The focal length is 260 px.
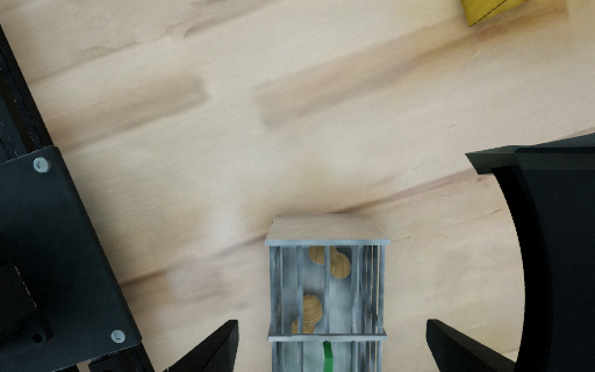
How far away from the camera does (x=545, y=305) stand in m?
0.01

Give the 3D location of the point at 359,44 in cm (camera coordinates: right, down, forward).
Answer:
(3.9, -8.8, 16.4)

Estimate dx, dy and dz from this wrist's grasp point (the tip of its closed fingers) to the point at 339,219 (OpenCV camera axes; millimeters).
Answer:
(11, -42, 51)

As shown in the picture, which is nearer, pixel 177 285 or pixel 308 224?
pixel 308 224

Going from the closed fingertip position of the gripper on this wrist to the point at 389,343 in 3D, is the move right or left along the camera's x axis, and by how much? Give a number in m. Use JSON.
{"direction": "right", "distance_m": 0.051}

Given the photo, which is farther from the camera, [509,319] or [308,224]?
[509,319]

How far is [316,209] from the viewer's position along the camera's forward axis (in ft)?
0.58

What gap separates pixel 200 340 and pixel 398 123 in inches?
7.90

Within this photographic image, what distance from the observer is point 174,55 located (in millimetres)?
165

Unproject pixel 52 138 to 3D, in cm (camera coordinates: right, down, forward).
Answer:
(-15.9, -3.1, 17.2)

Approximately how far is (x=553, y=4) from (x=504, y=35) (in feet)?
0.11

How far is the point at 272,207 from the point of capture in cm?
17.6

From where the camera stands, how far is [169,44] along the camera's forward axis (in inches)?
6.48

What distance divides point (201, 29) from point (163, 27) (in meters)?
0.02

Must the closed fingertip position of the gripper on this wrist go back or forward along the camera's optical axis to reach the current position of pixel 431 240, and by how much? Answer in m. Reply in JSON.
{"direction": "forward", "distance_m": 0.068}

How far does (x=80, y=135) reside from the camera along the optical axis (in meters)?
0.17

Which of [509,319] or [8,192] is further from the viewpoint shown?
[509,319]

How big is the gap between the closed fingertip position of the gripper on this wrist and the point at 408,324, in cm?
10.4

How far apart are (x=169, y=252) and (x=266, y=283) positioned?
0.229 ft

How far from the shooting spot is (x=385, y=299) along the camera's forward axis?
0.18 meters

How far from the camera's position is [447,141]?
170 millimetres

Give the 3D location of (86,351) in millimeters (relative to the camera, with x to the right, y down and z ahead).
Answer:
(-129, 101, 161)

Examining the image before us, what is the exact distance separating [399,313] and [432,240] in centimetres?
5.6

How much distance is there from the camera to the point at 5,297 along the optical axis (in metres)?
0.12

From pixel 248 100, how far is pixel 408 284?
16.3cm
